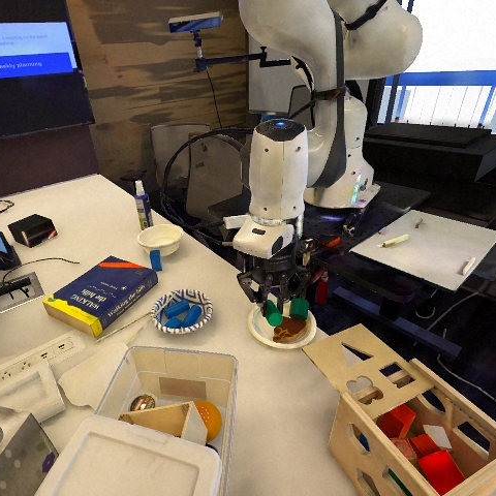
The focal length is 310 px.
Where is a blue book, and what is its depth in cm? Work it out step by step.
Position in the image: (119, 290)
Edges: (64, 322), (146, 267)
Size in pixels = sqrt((146 - 64)**2 + (322 - 267)**2) = 99 px
Real size ~ 25.2 cm
Distance = focal length * real size / size in pixels = 310 * 25.2 / 99 = 78.9 cm
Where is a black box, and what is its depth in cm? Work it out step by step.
Position in the image: (42, 225)
Edges: (14, 238), (51, 220)
Size in pixels = sqrt((51 - 14)**2 + (238 - 220)**2) = 41 px
Real size ~ 15.5 cm
Distance = focal length * real size / size in pixels = 310 * 15.5 / 41 = 117.2 cm
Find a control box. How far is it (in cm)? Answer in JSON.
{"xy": [450, 162], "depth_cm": 99.2}
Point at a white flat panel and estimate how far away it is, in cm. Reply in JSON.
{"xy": [438, 267], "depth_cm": 60.9}
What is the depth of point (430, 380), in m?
0.429
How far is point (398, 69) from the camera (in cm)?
59.9
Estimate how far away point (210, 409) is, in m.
0.529
